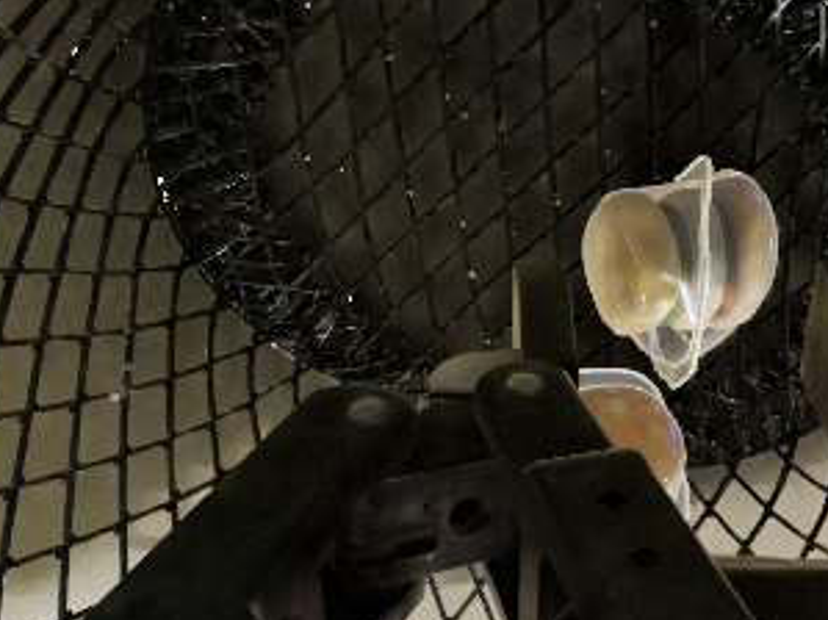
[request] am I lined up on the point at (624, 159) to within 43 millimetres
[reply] yes
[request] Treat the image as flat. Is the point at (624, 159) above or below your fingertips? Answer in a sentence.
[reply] In the image, the point at (624, 159) is above the fingertips.
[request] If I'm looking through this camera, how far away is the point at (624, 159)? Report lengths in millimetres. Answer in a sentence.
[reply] Measured from the camera, the point at (624, 159) is 181 millimetres away.
